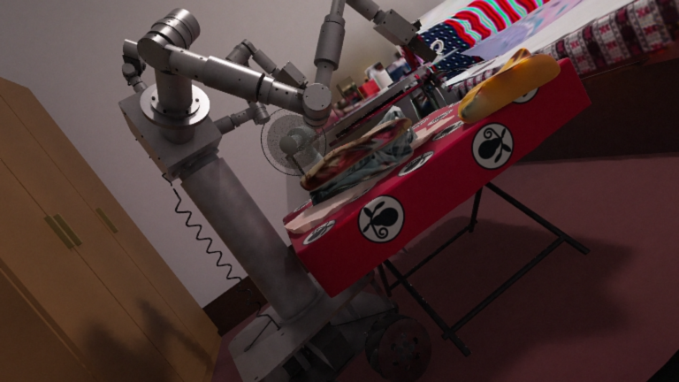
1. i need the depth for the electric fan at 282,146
71.0 inches.
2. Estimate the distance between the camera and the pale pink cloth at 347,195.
39.6 inches.
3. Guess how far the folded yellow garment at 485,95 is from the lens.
35.2 inches.
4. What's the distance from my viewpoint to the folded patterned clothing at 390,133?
37.6 inches.
